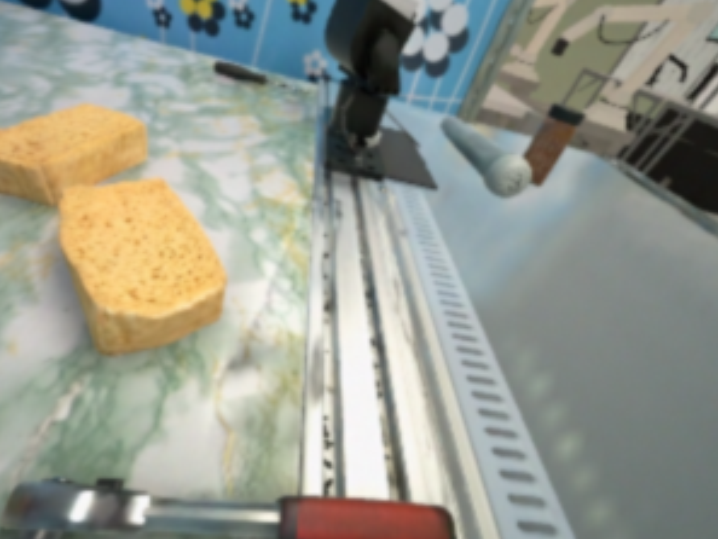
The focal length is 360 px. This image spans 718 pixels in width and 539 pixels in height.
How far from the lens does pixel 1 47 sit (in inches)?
15.05

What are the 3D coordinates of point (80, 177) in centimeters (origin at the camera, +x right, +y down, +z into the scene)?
(-20.2, -6.5, 22.9)

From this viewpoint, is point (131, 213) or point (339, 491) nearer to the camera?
point (339, 491)

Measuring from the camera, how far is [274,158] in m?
0.37

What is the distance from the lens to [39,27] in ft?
1.55

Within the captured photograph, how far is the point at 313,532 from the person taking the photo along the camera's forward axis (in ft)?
0.39

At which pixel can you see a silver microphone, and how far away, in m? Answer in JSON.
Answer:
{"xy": [504, 172], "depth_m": 0.443}

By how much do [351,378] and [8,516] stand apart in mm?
143

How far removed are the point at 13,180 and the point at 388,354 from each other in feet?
0.86

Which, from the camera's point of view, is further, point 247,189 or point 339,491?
point 247,189

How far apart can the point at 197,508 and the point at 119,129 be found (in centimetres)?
27.5

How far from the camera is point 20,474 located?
112mm

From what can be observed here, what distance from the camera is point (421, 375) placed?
0.693ft

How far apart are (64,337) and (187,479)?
0.308ft

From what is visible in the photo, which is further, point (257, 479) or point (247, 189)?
point (247, 189)

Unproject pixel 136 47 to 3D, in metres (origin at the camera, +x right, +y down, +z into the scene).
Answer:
(-0.366, -0.355, 0.531)

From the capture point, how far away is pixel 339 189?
364mm

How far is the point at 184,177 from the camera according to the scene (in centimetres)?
29.3
